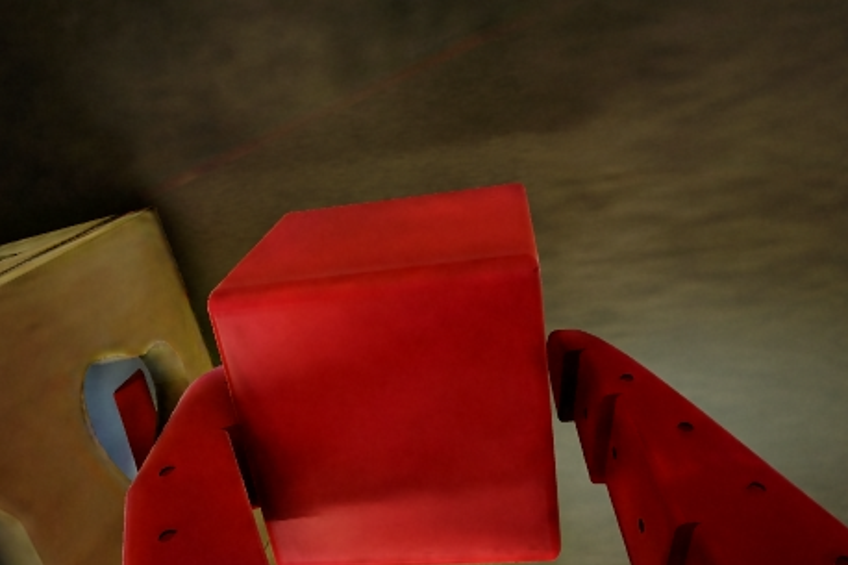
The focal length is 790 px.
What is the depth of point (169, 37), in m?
0.173
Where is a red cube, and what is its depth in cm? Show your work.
Position in the image: (389, 389)
Endpoints: (231, 397), (547, 370)
Apparent span = sqrt((547 - 231)**2 + (397 - 370)**2) = 317 px
Physical span ~ 3.5 cm
Depth = focal length * physical span / apparent span = 790 * 3.5 / 317 = 8.7 cm
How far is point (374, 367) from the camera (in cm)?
8.5
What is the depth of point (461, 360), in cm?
8.4
